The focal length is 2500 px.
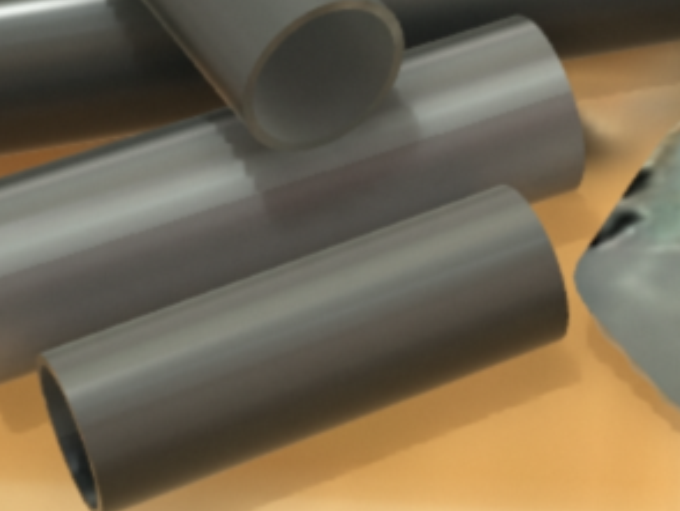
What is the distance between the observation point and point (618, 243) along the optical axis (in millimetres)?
405

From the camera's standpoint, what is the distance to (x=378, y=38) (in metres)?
0.399

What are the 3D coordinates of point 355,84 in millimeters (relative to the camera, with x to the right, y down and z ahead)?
(2, -28, 404)

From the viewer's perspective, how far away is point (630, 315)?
1.301ft

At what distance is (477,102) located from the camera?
41.0cm

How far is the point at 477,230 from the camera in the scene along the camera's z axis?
39.2cm

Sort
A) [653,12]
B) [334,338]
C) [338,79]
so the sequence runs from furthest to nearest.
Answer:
[653,12], [338,79], [334,338]

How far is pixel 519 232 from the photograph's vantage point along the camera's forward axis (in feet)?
1.285

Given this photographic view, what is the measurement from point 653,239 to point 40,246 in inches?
3.86

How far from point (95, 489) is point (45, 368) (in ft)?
0.067

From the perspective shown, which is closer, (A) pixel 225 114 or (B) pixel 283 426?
(B) pixel 283 426

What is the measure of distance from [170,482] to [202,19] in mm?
72

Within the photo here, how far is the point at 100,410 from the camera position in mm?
372

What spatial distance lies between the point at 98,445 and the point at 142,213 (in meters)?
0.043

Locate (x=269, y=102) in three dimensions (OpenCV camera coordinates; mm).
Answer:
(-11, -25, 405)

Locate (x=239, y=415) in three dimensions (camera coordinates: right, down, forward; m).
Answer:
(-0.015, 0.024, 0.378)

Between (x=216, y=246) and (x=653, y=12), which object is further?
(x=653, y=12)

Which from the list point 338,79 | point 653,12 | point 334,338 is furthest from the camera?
point 653,12

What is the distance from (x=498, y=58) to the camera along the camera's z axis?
414 mm

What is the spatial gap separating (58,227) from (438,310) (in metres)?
0.061

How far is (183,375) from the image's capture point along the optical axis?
37.6 centimetres

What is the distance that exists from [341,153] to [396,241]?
21 millimetres
